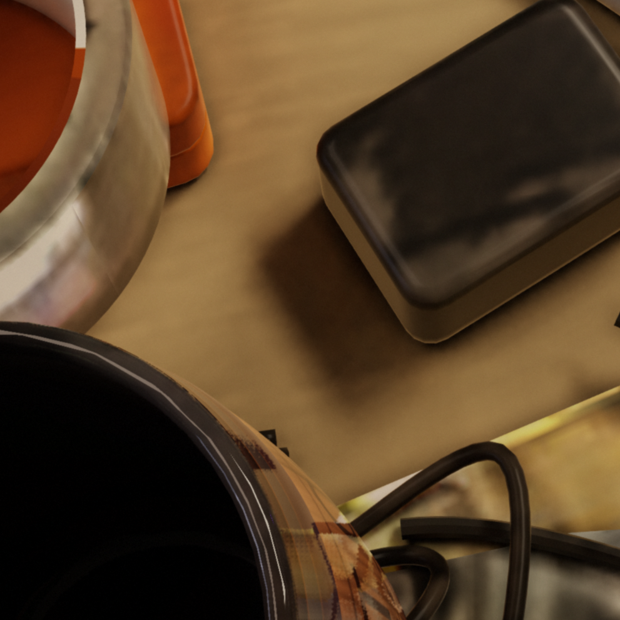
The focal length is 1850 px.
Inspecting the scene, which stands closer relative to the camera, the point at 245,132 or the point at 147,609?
the point at 147,609

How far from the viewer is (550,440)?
0.345 m

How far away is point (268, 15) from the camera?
39.0cm

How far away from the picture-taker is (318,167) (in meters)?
0.355

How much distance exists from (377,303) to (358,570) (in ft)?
0.369

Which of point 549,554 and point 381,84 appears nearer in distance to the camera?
point 549,554

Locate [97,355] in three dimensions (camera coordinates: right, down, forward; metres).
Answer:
(-0.027, 0.006, 0.234)

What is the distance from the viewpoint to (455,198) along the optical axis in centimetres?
34.4

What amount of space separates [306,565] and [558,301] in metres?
0.147

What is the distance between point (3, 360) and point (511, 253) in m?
0.123

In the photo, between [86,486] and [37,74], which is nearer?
[86,486]

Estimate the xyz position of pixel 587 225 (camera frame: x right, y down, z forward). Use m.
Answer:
(0.052, -0.016, 0.349)

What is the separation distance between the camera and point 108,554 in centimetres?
33.4

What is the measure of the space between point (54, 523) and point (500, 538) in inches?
3.17

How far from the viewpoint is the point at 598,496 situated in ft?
1.120

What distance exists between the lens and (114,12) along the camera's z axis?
0.304 m

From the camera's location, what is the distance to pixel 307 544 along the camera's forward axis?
23.4 centimetres

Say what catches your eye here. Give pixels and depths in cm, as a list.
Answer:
- black cable [512,475]: 33.0 cm
- black power adapter [442,234]: 34.2 cm
